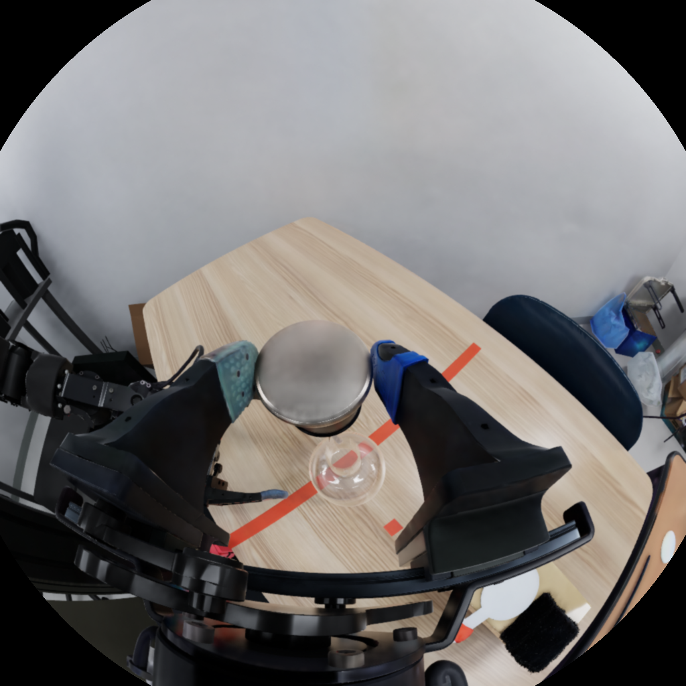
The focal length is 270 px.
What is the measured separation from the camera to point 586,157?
55.2cm

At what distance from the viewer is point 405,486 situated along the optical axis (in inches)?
13.15

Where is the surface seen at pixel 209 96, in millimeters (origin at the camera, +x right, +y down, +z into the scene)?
(-369, -679, 460)

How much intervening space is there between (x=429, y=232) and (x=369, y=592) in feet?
3.324

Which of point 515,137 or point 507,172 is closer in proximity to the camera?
point 515,137

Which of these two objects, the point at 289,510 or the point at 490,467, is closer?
the point at 490,467

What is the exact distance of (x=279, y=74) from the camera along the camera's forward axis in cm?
44.6

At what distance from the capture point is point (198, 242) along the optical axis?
84.7cm

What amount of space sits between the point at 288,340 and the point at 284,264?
0.593m

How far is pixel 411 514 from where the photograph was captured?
0.308 m

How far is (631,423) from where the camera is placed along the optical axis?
291mm

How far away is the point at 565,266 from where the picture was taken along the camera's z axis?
99.8cm

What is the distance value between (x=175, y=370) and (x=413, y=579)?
563mm

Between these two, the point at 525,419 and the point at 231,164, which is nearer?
the point at 525,419

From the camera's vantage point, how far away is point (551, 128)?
1.678 ft

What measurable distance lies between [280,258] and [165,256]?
57.9 centimetres

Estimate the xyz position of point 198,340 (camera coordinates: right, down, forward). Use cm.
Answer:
(-30.8, -0.5, 52.3)
